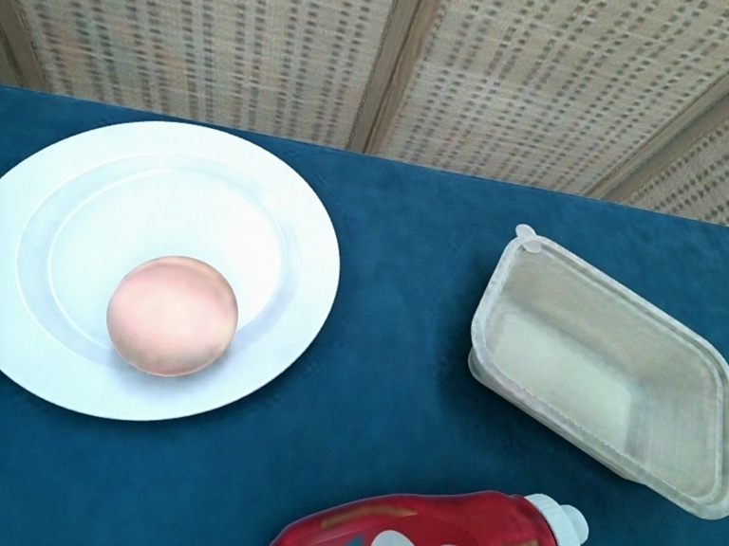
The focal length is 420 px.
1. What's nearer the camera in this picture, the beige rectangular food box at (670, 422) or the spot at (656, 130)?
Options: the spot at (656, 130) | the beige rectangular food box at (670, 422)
the beige rectangular food box at (670, 422)
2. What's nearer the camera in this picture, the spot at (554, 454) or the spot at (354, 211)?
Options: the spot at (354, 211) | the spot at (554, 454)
the spot at (554, 454)
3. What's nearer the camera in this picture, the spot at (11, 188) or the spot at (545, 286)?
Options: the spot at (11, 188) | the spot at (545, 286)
the spot at (11, 188)
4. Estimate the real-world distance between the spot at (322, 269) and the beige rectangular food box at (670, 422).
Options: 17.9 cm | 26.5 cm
26.5 cm
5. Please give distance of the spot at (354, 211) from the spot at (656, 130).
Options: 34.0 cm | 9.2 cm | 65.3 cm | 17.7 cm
65.3 cm
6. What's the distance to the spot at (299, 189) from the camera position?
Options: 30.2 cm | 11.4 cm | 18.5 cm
30.2 cm
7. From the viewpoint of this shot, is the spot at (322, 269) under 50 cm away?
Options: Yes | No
Yes
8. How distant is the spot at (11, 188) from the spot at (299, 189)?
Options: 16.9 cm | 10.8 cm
16.9 cm
